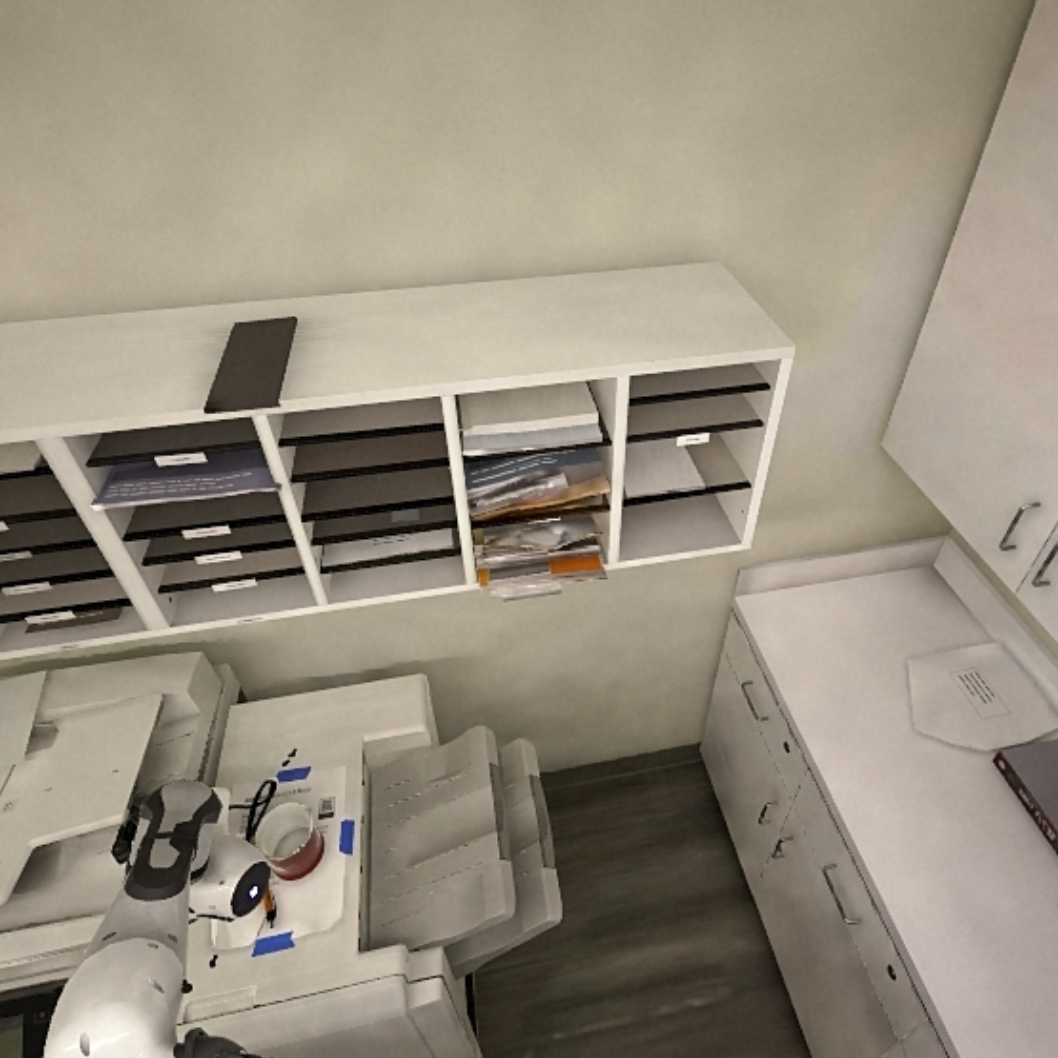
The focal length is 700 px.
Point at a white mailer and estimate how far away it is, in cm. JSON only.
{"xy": [944, 689], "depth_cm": 161.4}
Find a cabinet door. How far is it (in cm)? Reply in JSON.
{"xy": [816, 978], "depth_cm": 162.4}
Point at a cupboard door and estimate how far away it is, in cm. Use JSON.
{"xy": [1041, 412], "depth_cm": 113.6}
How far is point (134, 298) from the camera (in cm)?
109.7
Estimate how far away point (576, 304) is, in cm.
112.3
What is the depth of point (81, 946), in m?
1.057
